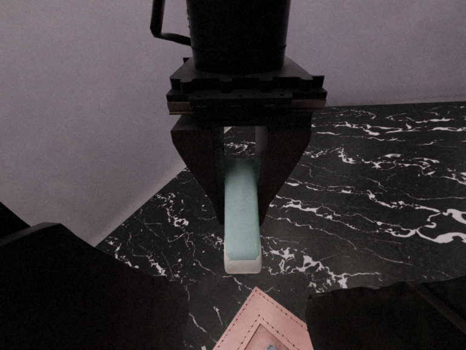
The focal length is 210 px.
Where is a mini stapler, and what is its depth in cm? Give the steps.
Pixel: (241, 226)
Opposite edges: (242, 158), (242, 273)
Apparent span = 273 − 158 = 115 px
True span ≈ 6.8 cm
Depth = focal length × true span ÷ apparent span = 210 × 6.8 ÷ 115 = 12.4 cm
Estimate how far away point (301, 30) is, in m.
0.579
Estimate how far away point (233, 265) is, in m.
0.117
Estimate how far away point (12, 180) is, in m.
0.418
